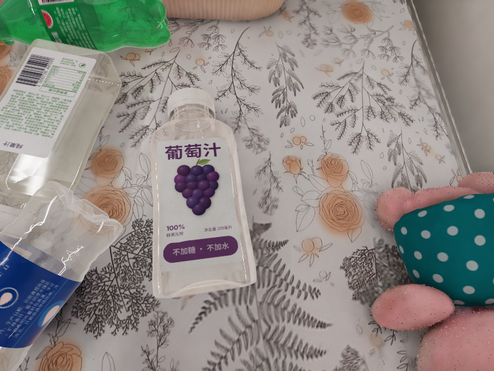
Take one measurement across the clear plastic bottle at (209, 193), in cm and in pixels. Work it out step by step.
Physical span ~ 6.1 cm
Edge pixels: (153, 202), (241, 188)
Span in pixels = sqrt((241 - 153)**2 + (202 - 188)**2) = 89 px
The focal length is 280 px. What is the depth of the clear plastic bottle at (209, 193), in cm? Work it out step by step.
Distance from the camera = focal length * physical span / span in pixels = 280 * 6.1 / 89 = 19.2 cm
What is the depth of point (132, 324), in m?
0.192
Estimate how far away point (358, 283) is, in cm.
21.8
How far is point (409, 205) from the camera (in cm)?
20.7
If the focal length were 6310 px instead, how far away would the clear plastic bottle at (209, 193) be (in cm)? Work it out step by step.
Distance from the camera = focal length * physical span / span in pixels = 6310 * 6.1 / 89 = 432.5 cm
